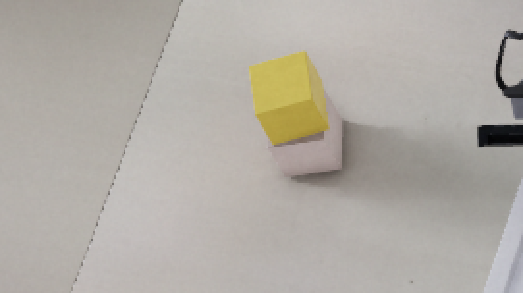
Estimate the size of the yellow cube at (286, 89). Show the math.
Actual size ≈ 8.1 cm
Edges: (278, 58), (299, 136)
Apparent size = √((299 − 278)² + (136 − 58)²) = 81 px
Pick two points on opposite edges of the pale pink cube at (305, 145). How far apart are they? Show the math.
Actual size ≈ 8.0 cm
Edges: (276, 163), (341, 124)
Apparent size = √((341 − 276)² + (163 − 124)²) = 76 px
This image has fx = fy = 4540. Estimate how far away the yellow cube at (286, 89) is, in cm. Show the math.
Distance from the camera = focal length × actual size / apparent size = 4540 × 8.1 / 81 = 454.0 cm
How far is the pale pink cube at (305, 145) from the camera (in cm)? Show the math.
Distance from the camera = focal length × actual size / apparent size = 4540 × 8.0 / 76 = 477.9 cm
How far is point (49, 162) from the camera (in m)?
4.67
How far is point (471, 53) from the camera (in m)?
4.60
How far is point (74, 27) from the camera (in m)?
4.75
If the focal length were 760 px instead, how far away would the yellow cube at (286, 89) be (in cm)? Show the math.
Distance from the camera = focal length × actual size / apparent size = 760 × 8.1 / 81 = 76.0 cm
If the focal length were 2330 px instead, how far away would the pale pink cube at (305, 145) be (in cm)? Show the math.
Distance from the camera = focal length × actual size / apparent size = 2330 × 8.0 / 76 = 245.3 cm
